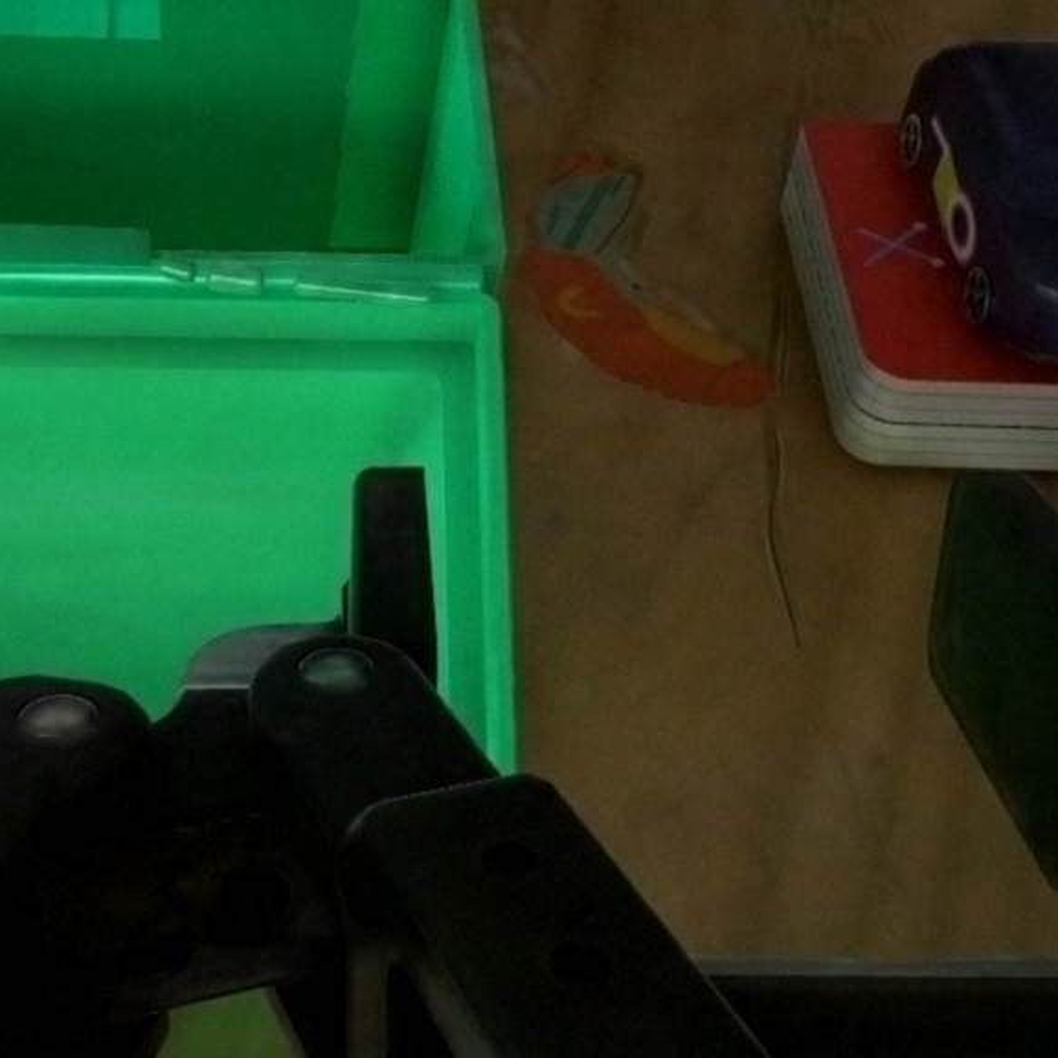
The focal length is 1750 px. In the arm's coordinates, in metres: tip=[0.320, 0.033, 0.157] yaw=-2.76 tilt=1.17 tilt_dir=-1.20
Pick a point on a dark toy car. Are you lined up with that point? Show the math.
Dark toy car: at (1044, 129)
Going straight down, the gripper lands at: (569, 964)
Offset right in the picture ≈ 0.078 m
Offset up in the picture ≈ 0.123 m
Picture right, in the arm's axes = (cos(yaw), sin(yaw)) = (cos(-2.76), sin(-2.76)) = (-0.928, -0.372)
Picture up, in the arm's axes = (-sin(yaw), cos(yaw)) = (0.372, -0.928)
Move = offset right × picture right + offset up × picture up = 0.078 × (-0.928, -0.372) + 0.123 × (0.372, -0.928) = (-0.027, -0.143) m
New position = tip + move = (0.320, 0.033) + (-0.027, -0.143) = (0.293, -0.110) m
Length of the move = √((-0.027)² + (-0.143)²) = 0.146 m
Lined up (within 0.02 m)? 0.146 ≥ 0.02, so no
